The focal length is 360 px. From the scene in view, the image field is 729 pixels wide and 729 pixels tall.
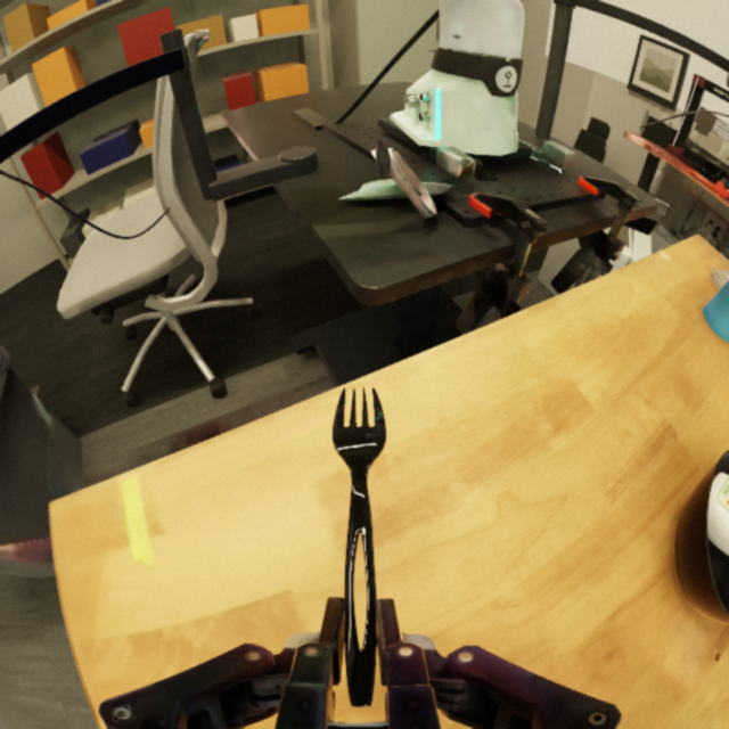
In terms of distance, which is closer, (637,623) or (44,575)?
(637,623)

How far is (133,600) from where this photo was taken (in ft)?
0.686

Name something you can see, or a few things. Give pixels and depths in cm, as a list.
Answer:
- filament printer (701, 163): 79.1 cm
- black fork (359, 440): 18.3 cm

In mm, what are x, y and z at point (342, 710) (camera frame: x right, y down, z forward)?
(-16, 243, 169)

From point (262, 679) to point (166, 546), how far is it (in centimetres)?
21.7

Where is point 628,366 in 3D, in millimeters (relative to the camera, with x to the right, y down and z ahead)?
(297, 2, 330)

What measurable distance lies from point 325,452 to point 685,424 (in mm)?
388

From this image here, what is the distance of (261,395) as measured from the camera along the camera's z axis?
3.905 ft

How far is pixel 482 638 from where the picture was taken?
7.77 inches

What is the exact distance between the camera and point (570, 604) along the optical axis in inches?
8.01

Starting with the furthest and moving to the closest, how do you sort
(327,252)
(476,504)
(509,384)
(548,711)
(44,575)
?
1. (44,575)
2. (327,252)
3. (509,384)
4. (476,504)
5. (548,711)

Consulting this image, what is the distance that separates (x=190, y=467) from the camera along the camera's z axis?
0.282 m

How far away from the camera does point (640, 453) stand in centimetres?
27.0

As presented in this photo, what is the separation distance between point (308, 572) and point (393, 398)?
16.5cm

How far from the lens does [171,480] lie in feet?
0.902

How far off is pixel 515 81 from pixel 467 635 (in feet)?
1.917

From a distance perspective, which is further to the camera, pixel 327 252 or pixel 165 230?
pixel 165 230

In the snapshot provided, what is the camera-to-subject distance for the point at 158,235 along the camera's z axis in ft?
2.850
